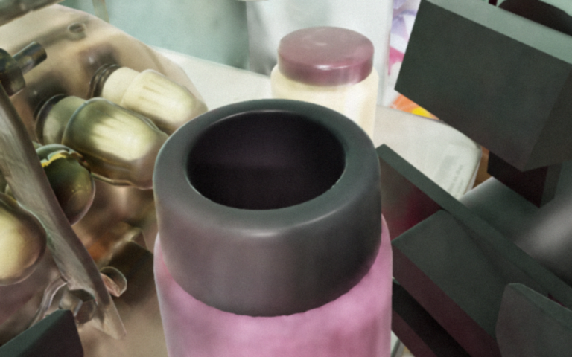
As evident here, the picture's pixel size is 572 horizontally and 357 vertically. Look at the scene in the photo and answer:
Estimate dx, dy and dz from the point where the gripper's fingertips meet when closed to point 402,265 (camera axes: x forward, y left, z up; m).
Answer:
(0.058, -0.037, 0.002)

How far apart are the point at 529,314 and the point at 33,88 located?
7.31 inches

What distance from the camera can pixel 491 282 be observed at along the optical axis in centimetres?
15.5

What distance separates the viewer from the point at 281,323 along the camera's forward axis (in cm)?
9.7

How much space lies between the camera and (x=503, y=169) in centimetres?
16.1

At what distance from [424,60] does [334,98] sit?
0.29 m

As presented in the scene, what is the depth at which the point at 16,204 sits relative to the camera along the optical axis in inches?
6.56

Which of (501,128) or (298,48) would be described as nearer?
(501,128)

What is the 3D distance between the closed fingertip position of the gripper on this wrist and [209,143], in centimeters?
4.1

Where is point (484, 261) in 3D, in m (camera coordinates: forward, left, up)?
(0.159, -0.059, -0.025)

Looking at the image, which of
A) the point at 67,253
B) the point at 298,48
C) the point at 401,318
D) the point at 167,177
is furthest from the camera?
the point at 298,48

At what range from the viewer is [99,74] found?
228 millimetres

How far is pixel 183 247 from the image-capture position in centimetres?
9.4

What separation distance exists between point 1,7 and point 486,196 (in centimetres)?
17.8

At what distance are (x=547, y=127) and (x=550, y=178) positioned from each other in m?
0.04

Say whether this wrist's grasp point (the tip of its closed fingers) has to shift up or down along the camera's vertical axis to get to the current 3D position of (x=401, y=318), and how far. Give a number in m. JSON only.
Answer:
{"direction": "down", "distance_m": 0.023}

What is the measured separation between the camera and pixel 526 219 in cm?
17.0

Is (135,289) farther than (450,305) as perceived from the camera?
Yes

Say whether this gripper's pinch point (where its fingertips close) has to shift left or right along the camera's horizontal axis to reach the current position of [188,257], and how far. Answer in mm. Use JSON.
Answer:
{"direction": "left", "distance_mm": 18}

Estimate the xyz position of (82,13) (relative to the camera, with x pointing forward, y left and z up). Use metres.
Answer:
(0.240, 0.092, 0.074)

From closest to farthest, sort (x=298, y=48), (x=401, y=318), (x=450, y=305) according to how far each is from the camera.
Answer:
(x=450, y=305), (x=401, y=318), (x=298, y=48)

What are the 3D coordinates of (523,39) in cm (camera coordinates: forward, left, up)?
(11.1, -5.0, 2.9)

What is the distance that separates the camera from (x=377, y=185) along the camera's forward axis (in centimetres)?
9.8

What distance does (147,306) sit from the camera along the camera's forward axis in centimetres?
24.6

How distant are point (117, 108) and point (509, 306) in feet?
0.51

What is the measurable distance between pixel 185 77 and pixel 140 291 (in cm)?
11.6
